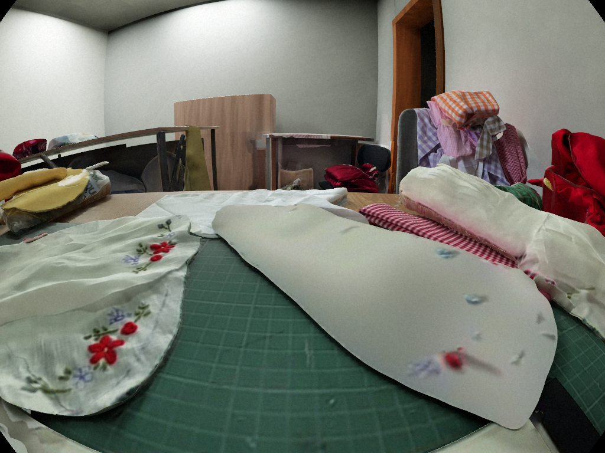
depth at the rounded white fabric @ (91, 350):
8 cm
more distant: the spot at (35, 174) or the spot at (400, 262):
the spot at (35, 174)
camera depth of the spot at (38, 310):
8 cm
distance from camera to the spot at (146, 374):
7 cm
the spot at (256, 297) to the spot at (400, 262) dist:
9 cm
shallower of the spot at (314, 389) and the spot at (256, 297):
the spot at (314, 389)
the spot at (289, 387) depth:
8 cm
